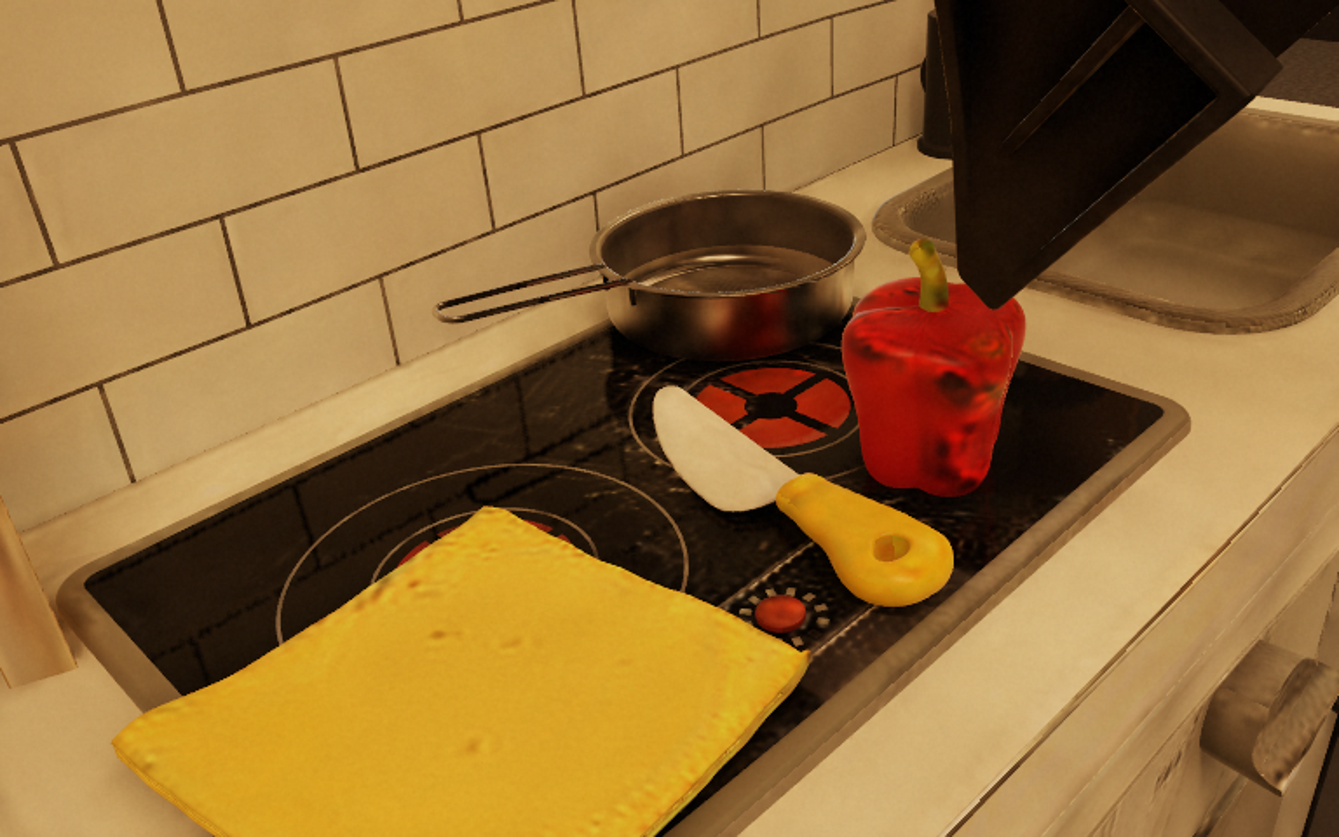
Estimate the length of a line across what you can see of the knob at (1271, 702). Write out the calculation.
Actual span ≈ 3.7 cm
Opposite edges: (1235, 770), (1298, 652)
Span in pixels = sqrt((1298 - 1235)^2 + (770 - 652)^2) = 134 px
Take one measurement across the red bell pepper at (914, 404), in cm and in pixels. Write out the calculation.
Actual span ≈ 5.9 cm
Opposite edges: (892, 486), (948, 282)
Span in pixels = sqrt((948 - 892)^2 + (486 - 282)^2) = 212 px
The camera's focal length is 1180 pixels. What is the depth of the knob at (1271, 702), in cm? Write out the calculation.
Distance = focal length * actual span / span in pixels = 1180 * 3.7 / 134 = 32.6 cm
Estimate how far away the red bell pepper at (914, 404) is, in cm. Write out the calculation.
Distance = focal length * actual span / span in pixels = 1180 * 5.9 / 212 = 32.8 cm
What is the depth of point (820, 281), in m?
0.394
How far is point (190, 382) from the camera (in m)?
0.375
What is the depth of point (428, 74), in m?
0.399
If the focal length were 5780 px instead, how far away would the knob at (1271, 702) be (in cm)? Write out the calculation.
Distance = focal length * actual span / span in pixels = 5780 * 3.7 / 134 = 159.6 cm
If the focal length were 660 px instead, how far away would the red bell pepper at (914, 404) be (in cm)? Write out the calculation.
Distance = focal length * actual span / span in pixels = 660 * 5.9 / 212 = 18.4 cm
